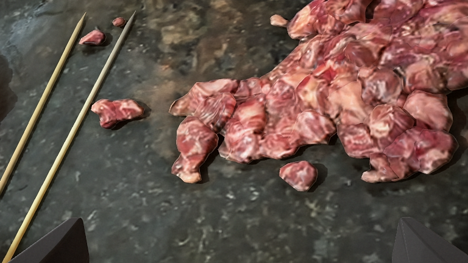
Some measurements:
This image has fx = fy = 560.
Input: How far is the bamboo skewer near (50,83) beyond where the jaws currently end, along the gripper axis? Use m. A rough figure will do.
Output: Something like 0.29 m.
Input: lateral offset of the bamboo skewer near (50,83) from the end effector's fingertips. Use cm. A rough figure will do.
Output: I'd say 14 cm to the left.
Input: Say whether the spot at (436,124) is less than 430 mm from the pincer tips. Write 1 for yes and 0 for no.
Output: 1
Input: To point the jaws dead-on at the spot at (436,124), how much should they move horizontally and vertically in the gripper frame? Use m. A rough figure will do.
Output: The sideways and vertical offset from the gripper's axis to the spot at (436,124) is 0.11 m to the right and 0.07 m down.
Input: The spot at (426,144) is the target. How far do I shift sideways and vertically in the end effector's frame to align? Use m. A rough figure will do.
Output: The sideways and vertical offset from the gripper's axis to the spot at (426,144) is 0.11 m to the right and 0.08 m down.
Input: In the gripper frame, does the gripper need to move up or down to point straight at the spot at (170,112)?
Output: For pointing at the spot at (170,112), the required vertical shift in the gripper's frame is down.
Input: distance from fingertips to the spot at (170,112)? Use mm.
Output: About 257 mm from the spot at (170,112).
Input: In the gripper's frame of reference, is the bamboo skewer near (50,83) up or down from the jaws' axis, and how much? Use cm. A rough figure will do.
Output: The up/down move of the end effector in its own frame that lines it up with the bamboo skewer near (50,83) is 10 cm down.
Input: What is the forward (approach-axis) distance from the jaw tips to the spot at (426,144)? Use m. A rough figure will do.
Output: The spot at (426,144) is 0.16 m ahead.
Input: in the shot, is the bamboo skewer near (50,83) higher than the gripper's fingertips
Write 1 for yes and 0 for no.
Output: 1.
